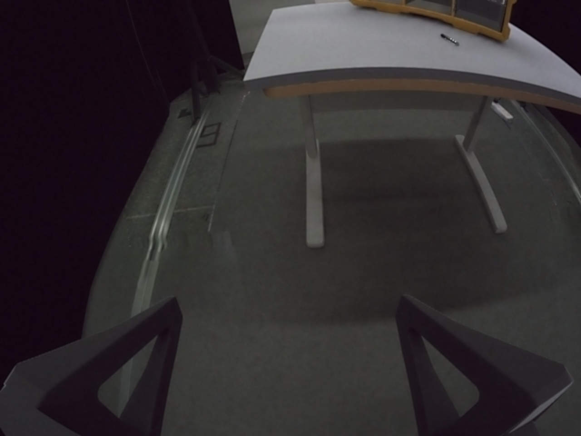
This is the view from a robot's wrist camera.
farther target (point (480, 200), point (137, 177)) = Point (137, 177).
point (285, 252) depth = 850 mm.
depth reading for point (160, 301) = 93 mm.
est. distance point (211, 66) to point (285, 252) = 1293 mm.
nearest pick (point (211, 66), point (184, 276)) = Point (184, 276).
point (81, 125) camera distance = 734 mm.
